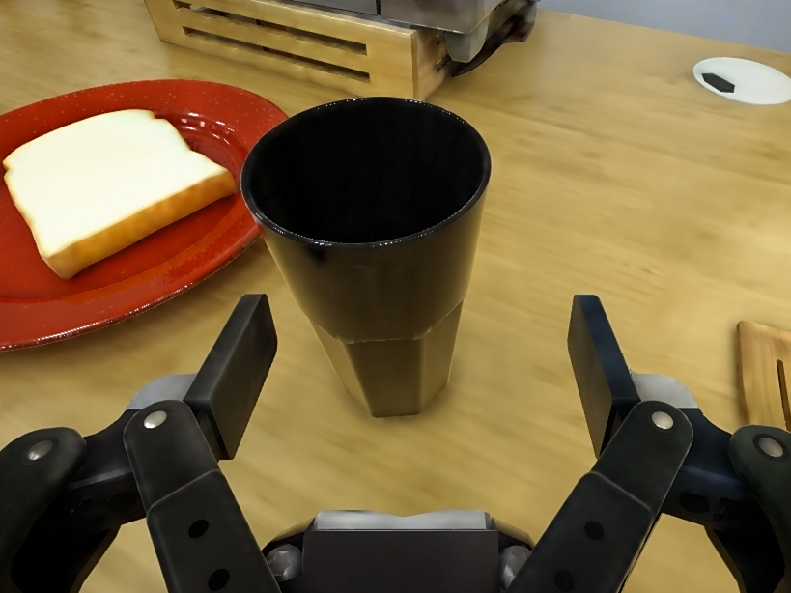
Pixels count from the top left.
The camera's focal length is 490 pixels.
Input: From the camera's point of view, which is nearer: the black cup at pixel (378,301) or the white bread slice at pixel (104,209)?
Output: black cup
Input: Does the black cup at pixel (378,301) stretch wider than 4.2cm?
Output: yes
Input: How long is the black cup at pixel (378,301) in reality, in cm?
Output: 10.9
